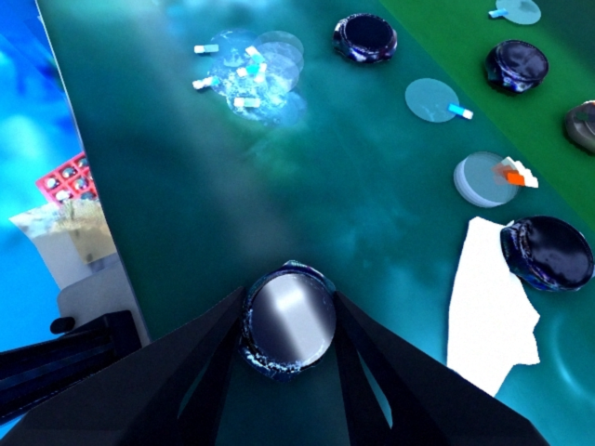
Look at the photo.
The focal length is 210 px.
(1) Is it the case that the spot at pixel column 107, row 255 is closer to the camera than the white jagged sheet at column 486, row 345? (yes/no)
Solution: no
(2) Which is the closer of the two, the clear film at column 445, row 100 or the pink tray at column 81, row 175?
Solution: Going with the clear film.
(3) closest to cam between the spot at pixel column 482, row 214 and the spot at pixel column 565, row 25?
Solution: I'd say the spot at pixel column 482, row 214.
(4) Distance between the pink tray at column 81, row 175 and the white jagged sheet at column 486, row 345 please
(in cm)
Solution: About 129.2 centimeters.
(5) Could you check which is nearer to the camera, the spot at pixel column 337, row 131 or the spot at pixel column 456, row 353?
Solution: Going with the spot at pixel column 456, row 353.
